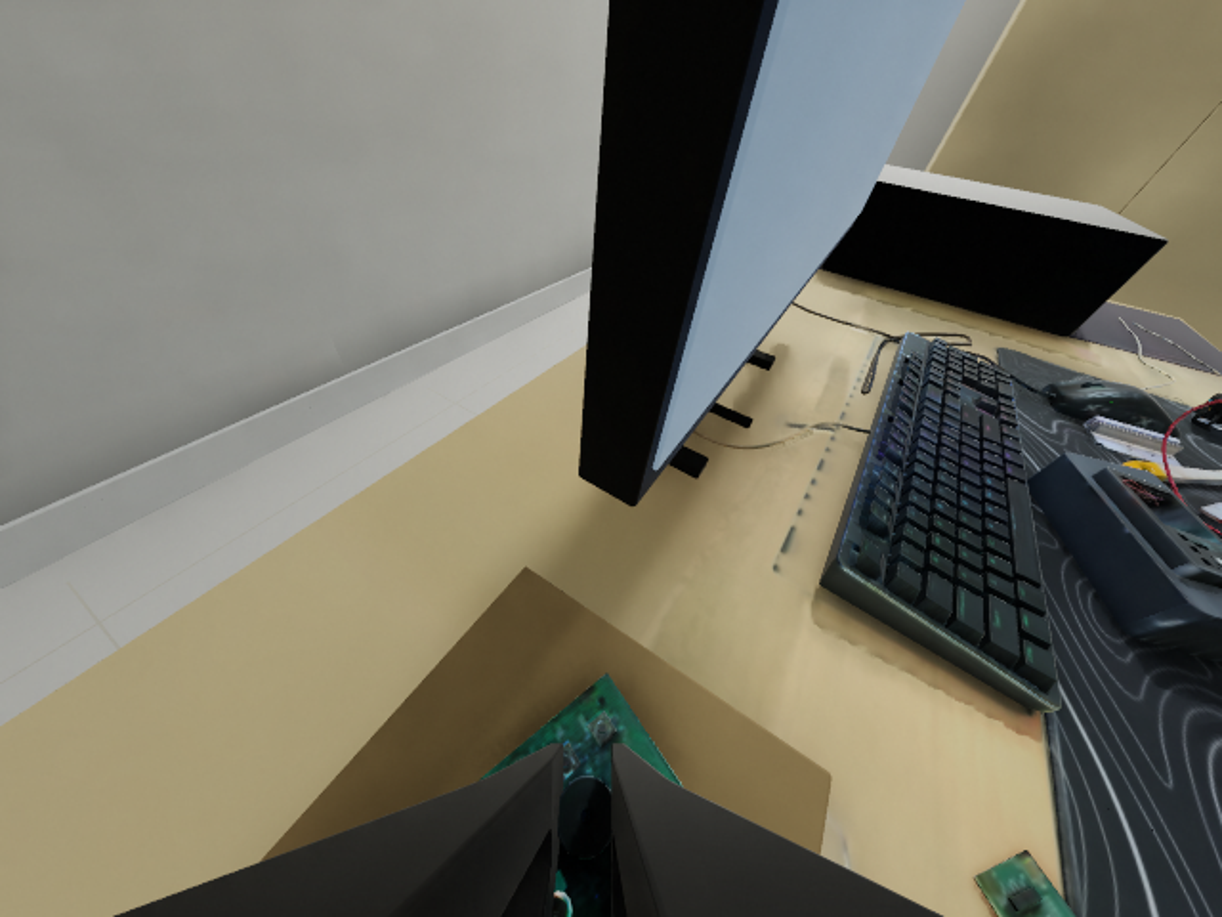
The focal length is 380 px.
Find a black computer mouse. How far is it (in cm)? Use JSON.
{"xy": [1095, 402], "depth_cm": 44.1}
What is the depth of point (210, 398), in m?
0.62
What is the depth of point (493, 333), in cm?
107.3
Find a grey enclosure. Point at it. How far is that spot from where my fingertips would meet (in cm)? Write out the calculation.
Where the fingertips would meet: at (587, 777), depth ~ 7.9 cm
Grey enclosure: at (1121, 526), depth ~ 28.0 cm
Forward = object depth - fingertip depth = 28.0 - 7.9 = 20.1 cm
Right of the fingertips ~ 38.1 cm
Down from the fingertips ~ -1.7 cm
Total distance = sqrt(forward**2 + right**2 + down**2) = sqrt(20.1**2 + 38.1**2 + (-1.7)**2) = 43.1 cm
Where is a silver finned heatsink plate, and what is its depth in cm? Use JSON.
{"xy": [1140, 444], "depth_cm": 42.0}
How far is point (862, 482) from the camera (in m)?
0.30
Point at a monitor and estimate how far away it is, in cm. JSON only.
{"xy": [695, 249], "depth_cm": 7.3}
